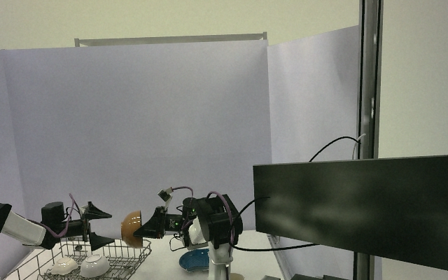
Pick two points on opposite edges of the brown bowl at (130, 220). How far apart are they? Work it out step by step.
Actual span ≈ 11.7 cm
Opposite edges: (130, 212), (132, 248)
Apparent span = √((132 - 130)² + (248 - 212)²) = 36 px
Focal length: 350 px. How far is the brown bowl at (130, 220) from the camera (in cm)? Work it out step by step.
Depth = focal length × actual span / apparent span = 350 × 11.7 / 36 = 113.7 cm
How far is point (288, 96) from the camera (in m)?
1.319
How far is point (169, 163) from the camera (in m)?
1.690
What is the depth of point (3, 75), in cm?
157.0
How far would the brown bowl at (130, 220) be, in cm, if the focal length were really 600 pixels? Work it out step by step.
Depth = focal length × actual span / apparent span = 600 × 11.7 / 36 = 195.0 cm
